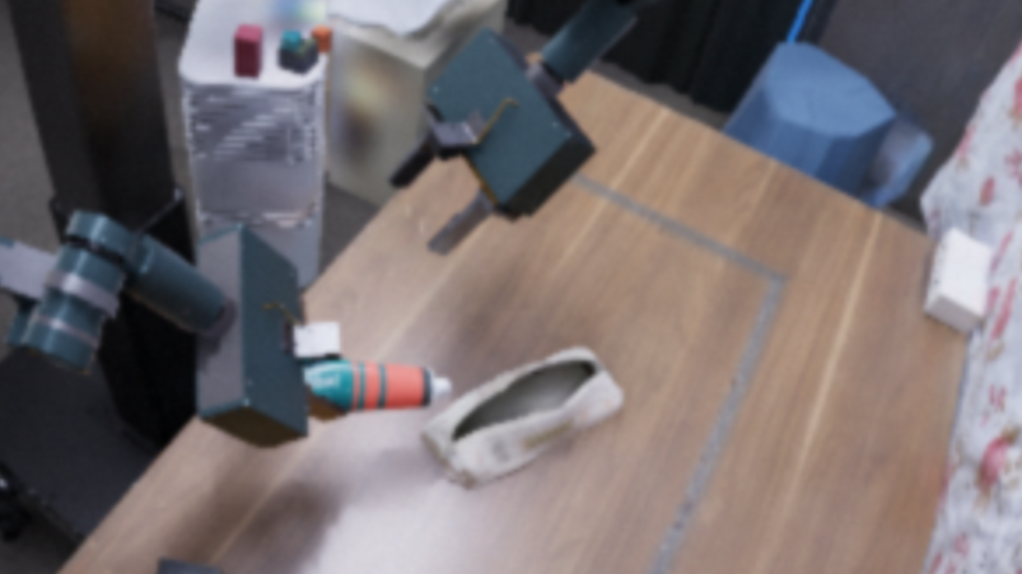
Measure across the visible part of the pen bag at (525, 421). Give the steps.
True span ≈ 8.5 cm
Edge pixels: (499, 378), (542, 450)
Apparent span = √((542 − 499)² + (450 − 378)²) = 84 px
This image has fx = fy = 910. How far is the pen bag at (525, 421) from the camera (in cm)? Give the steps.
Distance from the camera = focal length × true span ÷ apparent span = 910 × 8.5 ÷ 84 = 92.1 cm
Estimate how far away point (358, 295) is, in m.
0.997
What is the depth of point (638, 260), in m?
1.098
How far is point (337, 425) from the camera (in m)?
0.883
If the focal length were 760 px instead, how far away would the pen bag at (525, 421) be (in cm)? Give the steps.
Distance from the camera = focal length × true span ÷ apparent span = 760 × 8.5 ÷ 84 = 76.9 cm
